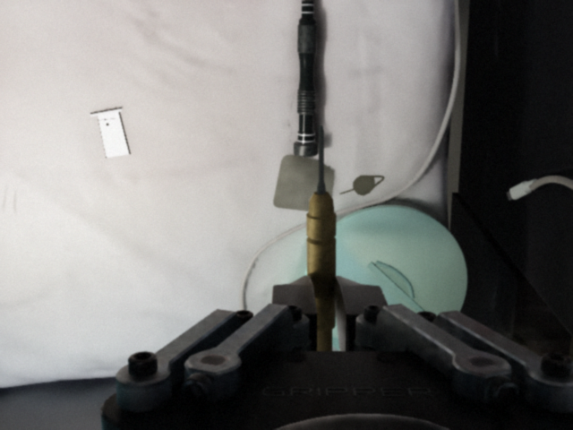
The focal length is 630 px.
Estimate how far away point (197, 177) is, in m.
0.445
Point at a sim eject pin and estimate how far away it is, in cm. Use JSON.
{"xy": [366, 186], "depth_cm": 44.4}
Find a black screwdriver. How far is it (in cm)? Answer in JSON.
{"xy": [312, 147], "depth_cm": 42.0}
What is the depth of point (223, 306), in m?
0.479
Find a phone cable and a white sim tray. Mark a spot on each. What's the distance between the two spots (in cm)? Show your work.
Phone cable: at (534, 183), depth ~ 42.2 cm
White sim tray: at (113, 133), depth ~ 43.4 cm
Offset in the image plane ~ 28.8 cm
Depth offset = 43.4 - 42.2 = 1.2 cm
Total distance = sqrt(offset in the image plane**2 + depth offset**2) = sqrt(28.8**2 + 1.2**2) = 28.8 cm
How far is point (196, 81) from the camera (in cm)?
42.2
